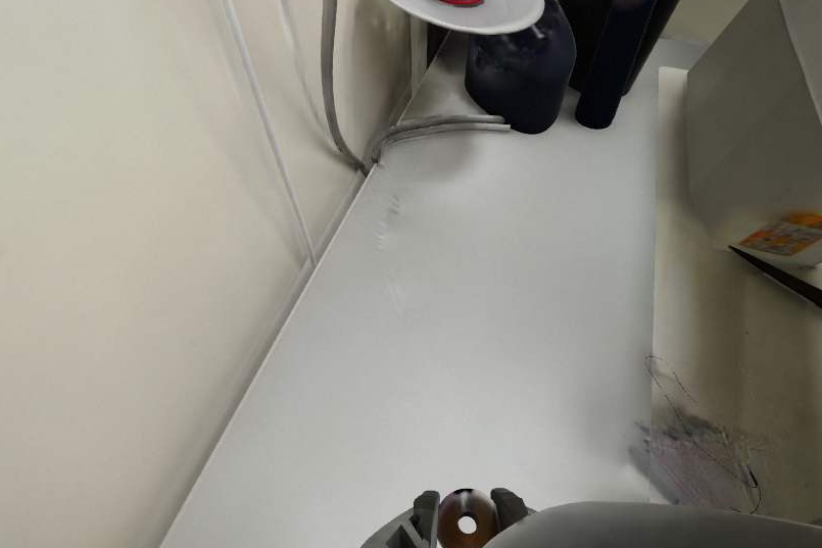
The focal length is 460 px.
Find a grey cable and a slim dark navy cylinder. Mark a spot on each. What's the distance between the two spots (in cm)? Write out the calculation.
Grey cable: at (378, 140), depth: about 43.9 cm
Slim dark navy cylinder: at (603, 103), depth: about 44.7 cm
Offset across the image: about 22.0 cm
Depth offset = 44.7 - 43.9 = 0.8 cm
Total distance = sqrt(offset across the image^2 + depth offset^2) = sqrt(22.0^2 + 0.8^2) = 22.0 cm
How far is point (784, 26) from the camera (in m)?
0.34
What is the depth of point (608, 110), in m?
0.45
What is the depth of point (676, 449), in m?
0.29
